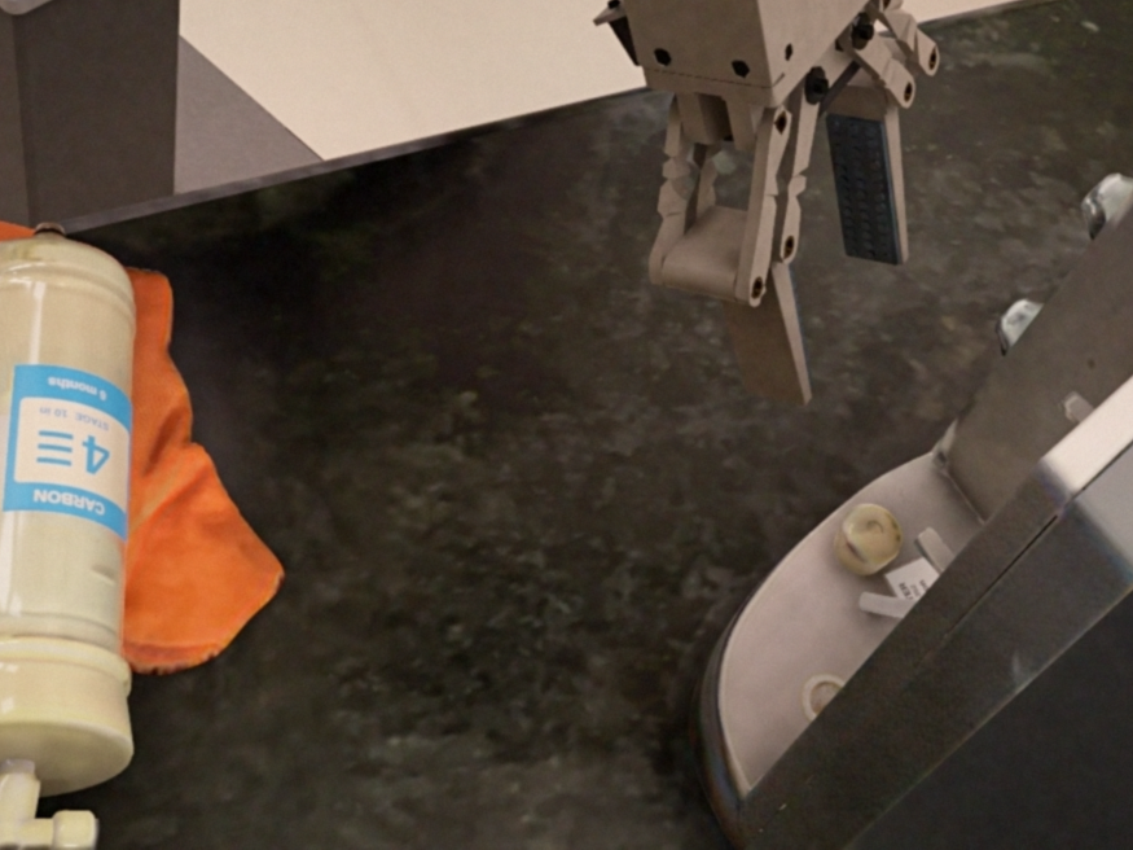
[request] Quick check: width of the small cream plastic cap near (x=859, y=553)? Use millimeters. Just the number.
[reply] 24
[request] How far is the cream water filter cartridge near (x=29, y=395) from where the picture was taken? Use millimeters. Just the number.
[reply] 499
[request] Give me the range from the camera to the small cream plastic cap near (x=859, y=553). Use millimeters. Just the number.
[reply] 559
